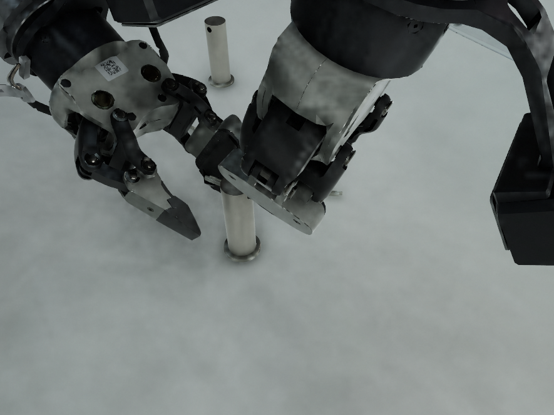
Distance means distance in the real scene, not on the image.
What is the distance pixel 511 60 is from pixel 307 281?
15.16 inches

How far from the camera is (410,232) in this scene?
336 mm

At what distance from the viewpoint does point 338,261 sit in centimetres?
31.9

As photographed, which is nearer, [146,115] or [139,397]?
[139,397]

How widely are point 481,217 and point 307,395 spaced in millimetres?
196

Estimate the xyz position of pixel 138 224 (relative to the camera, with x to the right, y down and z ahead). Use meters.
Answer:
(-0.104, 0.012, 0.343)

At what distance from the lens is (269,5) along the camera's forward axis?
0.600 meters

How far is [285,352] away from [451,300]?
0.117m

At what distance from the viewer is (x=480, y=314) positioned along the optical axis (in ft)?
0.949

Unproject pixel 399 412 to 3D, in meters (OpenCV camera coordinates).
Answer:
(0.068, 0.114, 0.249)

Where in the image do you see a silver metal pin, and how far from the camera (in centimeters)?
(246, 239), 30.7 centimeters

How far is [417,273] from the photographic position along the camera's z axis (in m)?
0.311

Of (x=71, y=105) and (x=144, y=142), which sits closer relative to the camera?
(x=71, y=105)

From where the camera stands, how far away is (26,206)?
35.6 centimetres

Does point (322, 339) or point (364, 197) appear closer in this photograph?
point (322, 339)

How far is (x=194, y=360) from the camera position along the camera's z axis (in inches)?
10.65

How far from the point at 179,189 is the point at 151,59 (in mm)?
106

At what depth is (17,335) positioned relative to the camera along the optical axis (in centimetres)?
28.3
